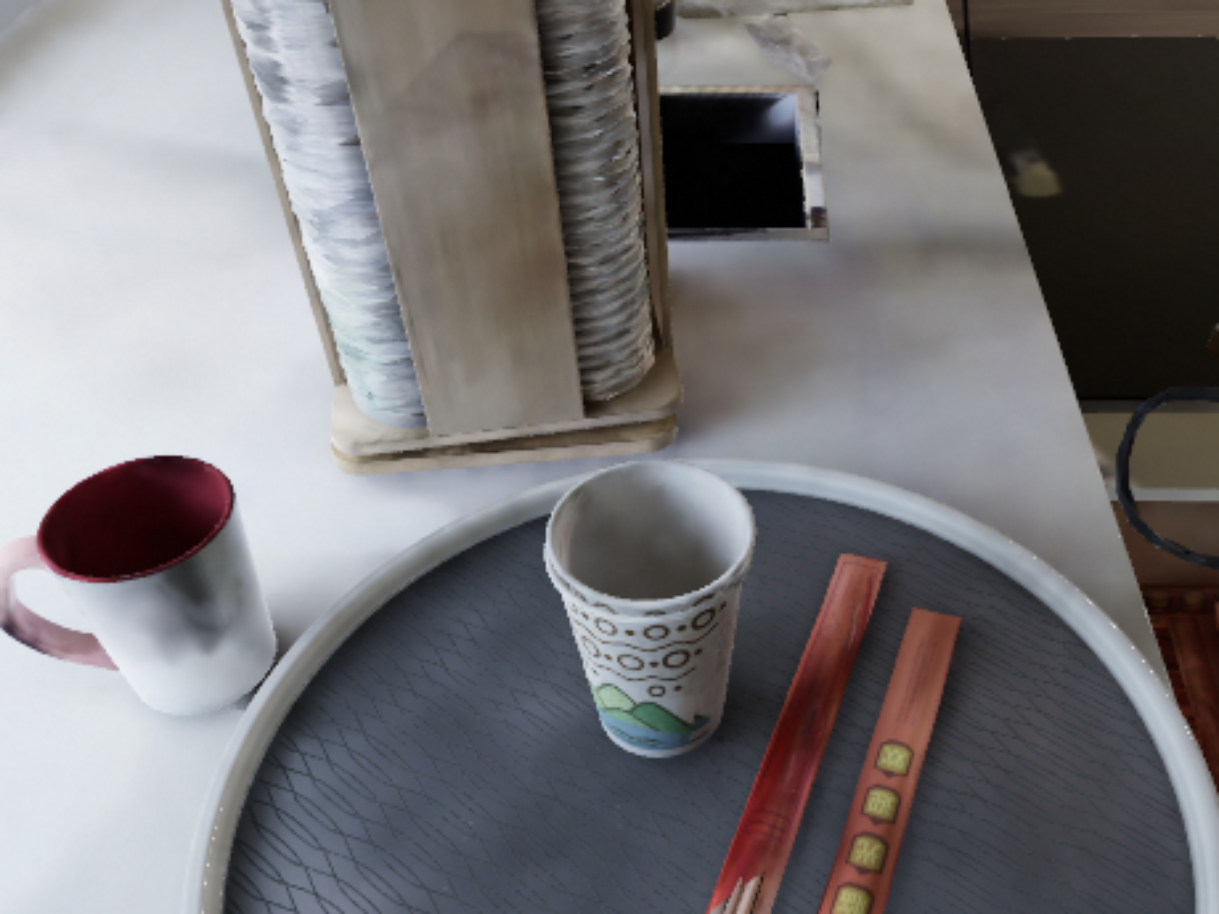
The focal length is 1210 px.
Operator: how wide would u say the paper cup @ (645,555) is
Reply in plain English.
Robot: 8.6cm
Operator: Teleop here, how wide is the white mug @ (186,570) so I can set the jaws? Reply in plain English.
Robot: Looks like 12.5cm.
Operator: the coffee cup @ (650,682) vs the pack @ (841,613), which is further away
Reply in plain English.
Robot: I think the pack.
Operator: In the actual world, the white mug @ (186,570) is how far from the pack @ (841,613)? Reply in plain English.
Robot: Estimated: 31.5cm.
